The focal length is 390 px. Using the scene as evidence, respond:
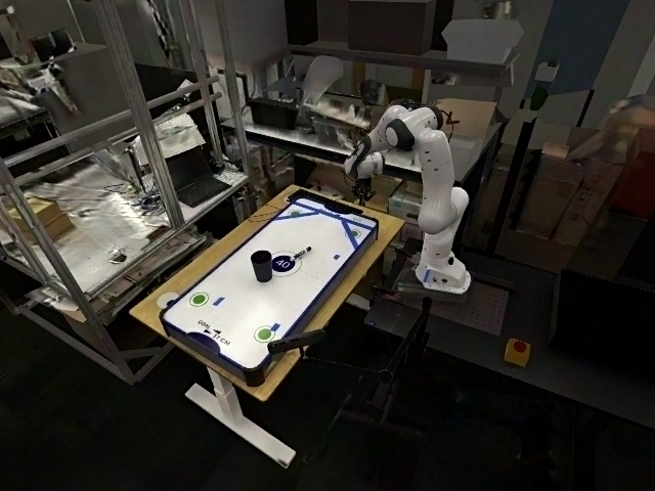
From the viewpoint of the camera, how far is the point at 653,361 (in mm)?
1314

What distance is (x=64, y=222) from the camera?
84.04 inches

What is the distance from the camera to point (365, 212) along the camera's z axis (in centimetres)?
220.1

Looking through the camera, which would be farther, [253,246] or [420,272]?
[253,246]

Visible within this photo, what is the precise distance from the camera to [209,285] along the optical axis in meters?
1.646

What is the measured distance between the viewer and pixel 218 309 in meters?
1.544

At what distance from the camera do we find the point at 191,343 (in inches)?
57.46

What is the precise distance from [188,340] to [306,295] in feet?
1.599

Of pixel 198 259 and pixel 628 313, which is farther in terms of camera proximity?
pixel 198 259

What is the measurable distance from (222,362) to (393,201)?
1.470 metres

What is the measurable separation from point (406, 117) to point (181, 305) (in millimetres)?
1127

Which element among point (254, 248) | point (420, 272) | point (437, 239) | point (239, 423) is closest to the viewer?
point (437, 239)

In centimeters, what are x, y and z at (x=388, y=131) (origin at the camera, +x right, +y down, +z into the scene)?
(21.2, -40.0, 136.9)

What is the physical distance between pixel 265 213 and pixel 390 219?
702 millimetres

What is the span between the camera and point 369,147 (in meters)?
1.576

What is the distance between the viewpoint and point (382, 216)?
216.8 cm

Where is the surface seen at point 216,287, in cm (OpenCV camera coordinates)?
(-47.3, 18.0, 163.6)
